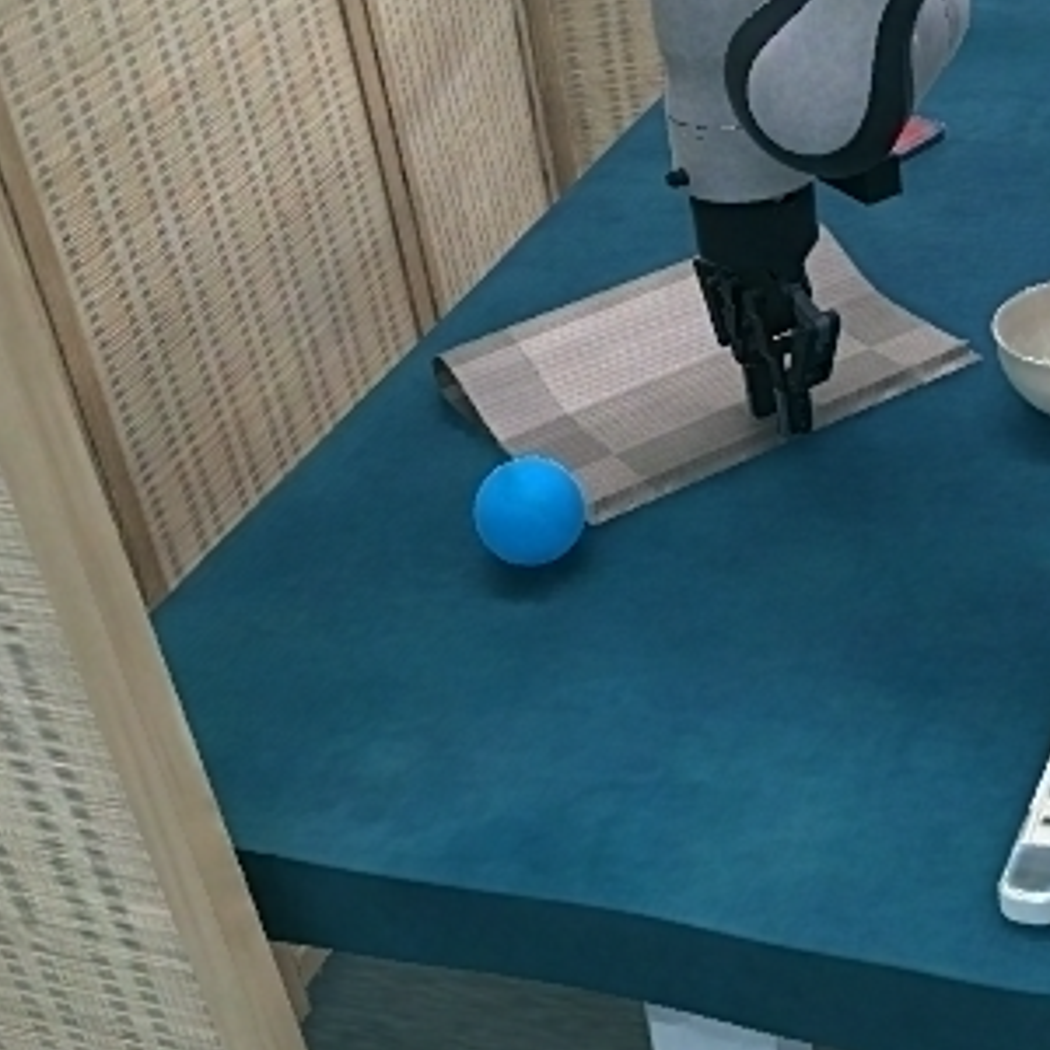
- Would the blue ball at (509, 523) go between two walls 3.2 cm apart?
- No
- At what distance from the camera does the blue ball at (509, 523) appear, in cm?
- Roughly 121 cm
